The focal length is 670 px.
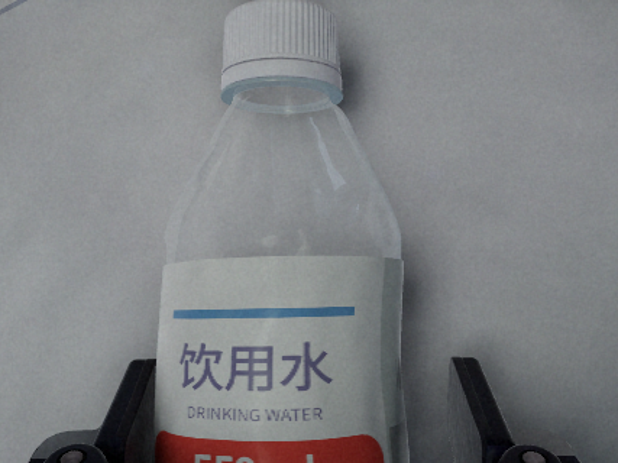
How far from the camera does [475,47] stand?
210 mm

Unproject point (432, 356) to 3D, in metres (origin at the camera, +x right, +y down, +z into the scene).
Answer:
(0.038, 0.038, 0.206)

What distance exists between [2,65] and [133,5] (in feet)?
0.148

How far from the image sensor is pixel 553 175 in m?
0.209

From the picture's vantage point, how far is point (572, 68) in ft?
0.686

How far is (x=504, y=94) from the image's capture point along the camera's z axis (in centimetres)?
21.0

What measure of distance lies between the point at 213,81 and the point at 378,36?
2.10 inches

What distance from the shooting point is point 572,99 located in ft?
0.686

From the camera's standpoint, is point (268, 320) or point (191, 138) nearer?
point (268, 320)

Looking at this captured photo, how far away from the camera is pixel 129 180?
208mm

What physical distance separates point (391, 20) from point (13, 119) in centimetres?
12.1

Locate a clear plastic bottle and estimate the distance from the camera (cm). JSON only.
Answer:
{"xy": [284, 238], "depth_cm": 14.5}

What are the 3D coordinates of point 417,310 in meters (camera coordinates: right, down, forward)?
(0.033, 0.024, 0.207)

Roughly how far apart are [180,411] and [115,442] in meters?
0.015

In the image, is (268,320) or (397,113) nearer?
(268,320)

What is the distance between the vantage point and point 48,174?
208 mm

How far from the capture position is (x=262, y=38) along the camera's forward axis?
165 mm

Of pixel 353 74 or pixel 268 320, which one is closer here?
pixel 268 320
